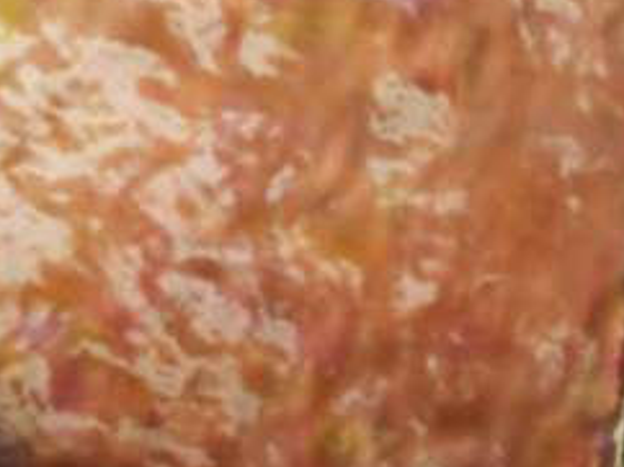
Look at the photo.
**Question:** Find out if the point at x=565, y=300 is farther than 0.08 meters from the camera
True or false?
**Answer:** True.

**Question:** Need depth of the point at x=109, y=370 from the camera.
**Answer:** 0.127 meters.

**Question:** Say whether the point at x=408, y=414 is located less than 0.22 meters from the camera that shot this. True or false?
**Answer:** True.

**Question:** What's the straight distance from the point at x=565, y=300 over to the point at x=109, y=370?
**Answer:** 0.037 meters.

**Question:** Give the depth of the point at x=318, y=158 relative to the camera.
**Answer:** 0.126 meters.

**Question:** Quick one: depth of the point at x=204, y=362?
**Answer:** 0.126 meters.

